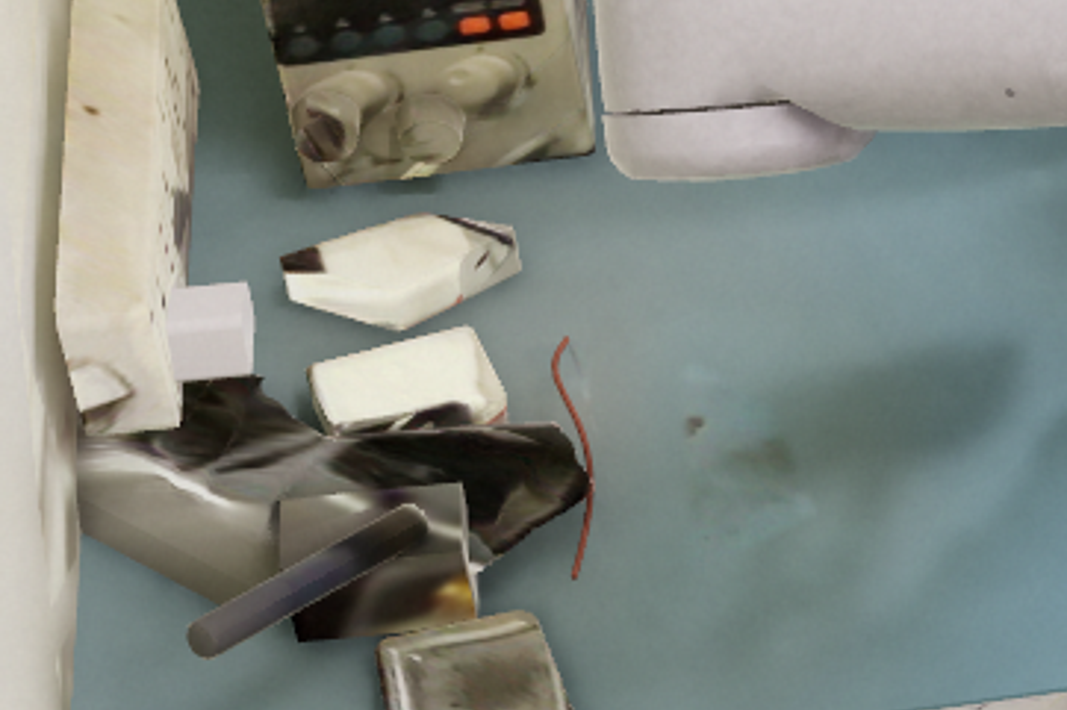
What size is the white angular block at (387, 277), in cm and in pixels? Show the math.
Physical span ≈ 10.2 cm
Edge pixels: (307, 303), (515, 237)
Span in pixels = √((515 - 307)² + (303 - 237)²) = 218 px
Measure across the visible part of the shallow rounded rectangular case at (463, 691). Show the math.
Physical span ≈ 7.6 cm
Edge pixels: (386, 707), (559, 672)
Span in pixels = √((559 - 386)² + (707 - 672)²) = 177 px
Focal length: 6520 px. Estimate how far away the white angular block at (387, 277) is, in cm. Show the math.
Depth = focal length × physical span / span in pixels = 6520 × 10.2 / 218 = 305.1 cm
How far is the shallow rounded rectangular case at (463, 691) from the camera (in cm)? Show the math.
Depth = focal length × physical span / span in pixels = 6520 × 7.6 / 177 = 280.0 cm
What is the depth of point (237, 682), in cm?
285.3
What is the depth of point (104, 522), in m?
2.910
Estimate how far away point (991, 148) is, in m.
3.027
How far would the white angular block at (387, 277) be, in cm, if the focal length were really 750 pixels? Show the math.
Depth = focal length × physical span / span in pixels = 750 × 10.2 / 218 = 35.1 cm
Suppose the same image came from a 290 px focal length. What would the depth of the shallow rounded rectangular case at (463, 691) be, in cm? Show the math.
Depth = focal length × physical span / span in pixels = 290 × 7.6 / 177 = 12.5 cm
